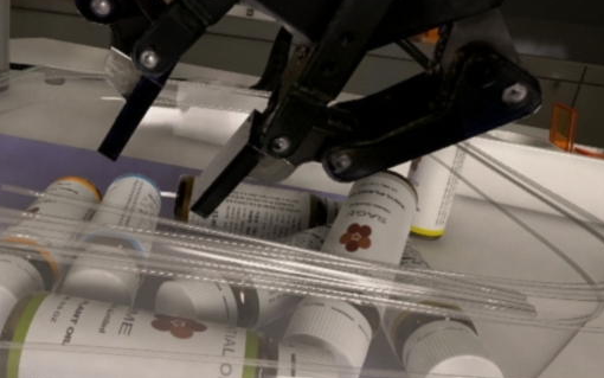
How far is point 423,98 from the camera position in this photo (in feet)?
0.521

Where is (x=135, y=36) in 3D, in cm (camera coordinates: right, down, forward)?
(-4.8, -4.4, 13.3)

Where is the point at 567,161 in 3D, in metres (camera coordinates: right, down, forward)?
(0.159, -0.020, 0.343)

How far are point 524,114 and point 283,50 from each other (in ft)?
0.777

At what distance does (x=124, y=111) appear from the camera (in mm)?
146

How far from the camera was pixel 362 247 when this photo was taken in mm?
156

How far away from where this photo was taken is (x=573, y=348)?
0.207m

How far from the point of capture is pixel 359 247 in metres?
0.156

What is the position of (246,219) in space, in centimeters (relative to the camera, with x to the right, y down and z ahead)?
(-2.4, 1.2, 20.6)

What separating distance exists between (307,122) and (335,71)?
0.019 metres

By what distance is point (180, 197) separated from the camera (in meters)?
0.201

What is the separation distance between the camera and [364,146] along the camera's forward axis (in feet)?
0.483

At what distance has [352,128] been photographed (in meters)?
0.163

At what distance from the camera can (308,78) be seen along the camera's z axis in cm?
13.0
